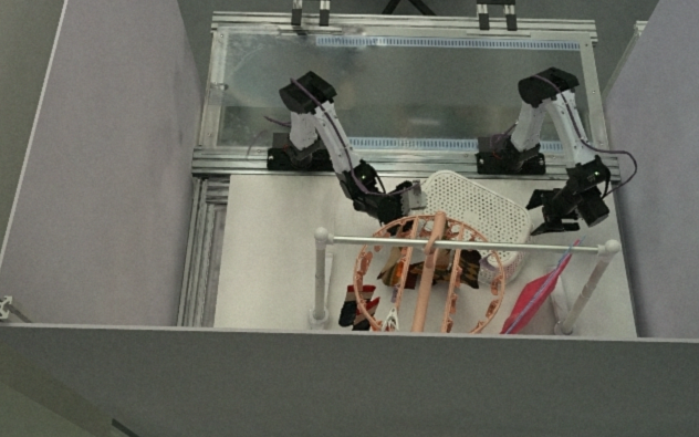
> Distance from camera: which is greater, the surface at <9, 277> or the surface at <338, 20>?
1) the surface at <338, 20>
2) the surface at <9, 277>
1) the surface at <338, 20>
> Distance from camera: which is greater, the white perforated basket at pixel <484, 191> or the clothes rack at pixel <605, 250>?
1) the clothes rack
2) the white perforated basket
2) the white perforated basket
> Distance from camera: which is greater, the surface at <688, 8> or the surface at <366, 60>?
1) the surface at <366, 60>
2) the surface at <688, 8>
1) the surface at <366, 60>
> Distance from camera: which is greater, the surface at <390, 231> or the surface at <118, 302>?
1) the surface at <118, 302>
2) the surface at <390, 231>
2) the surface at <390, 231>
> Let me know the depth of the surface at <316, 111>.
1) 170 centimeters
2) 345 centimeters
1) 170 centimeters
